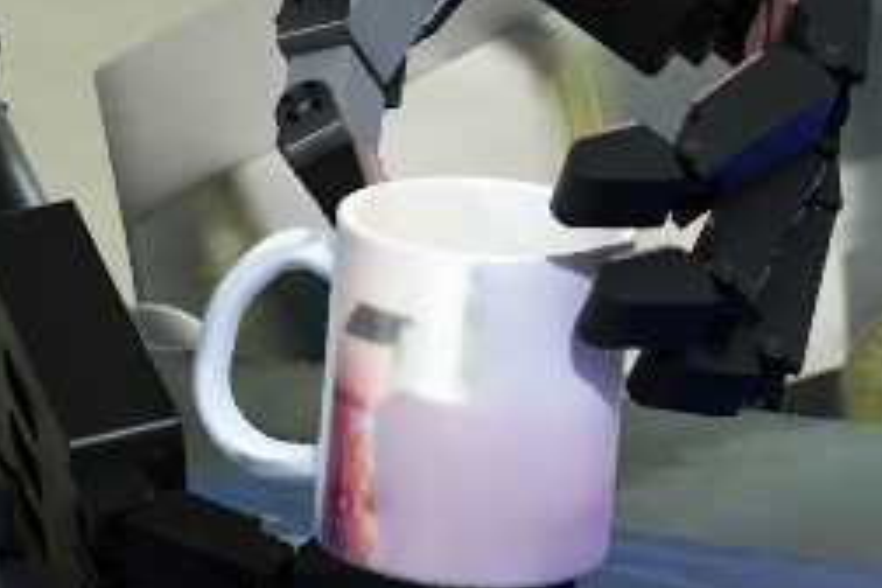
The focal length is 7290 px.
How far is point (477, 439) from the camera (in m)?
2.111
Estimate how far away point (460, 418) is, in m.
2.110
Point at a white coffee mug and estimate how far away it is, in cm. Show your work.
Pixel: (477, 428)
Edges: (192, 357), (622, 396)
Apparent size = √((622 - 192)² + (396 - 357)²) = 432 px
Real size ≈ 12.8 cm
Distance = focal length · real size / apparent size = 7290 · 12.8 / 432 = 216.0 cm
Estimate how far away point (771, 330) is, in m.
2.133
